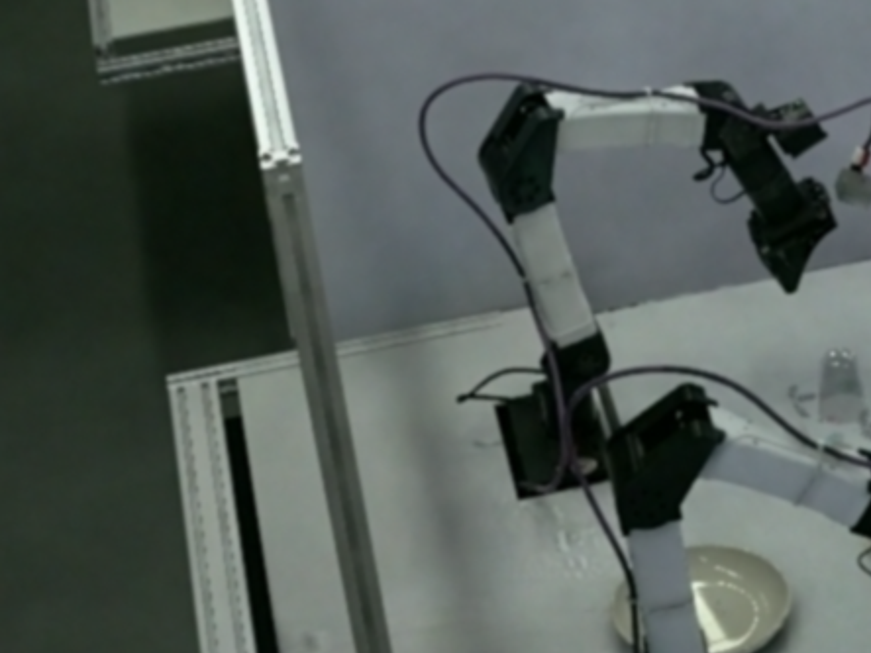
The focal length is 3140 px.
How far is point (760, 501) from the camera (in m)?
3.63
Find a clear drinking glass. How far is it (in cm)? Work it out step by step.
Position in the image: (842, 391)
Opposite edges: (842, 349), (842, 423)
Span in the image = 423 - 349 = 74 px
Actual span: about 8.8 cm
Distance = focal length * actual span / span in the image = 3140 * 8.8 / 74 = 373.4 cm
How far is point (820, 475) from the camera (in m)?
3.05
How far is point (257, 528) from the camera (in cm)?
374.1
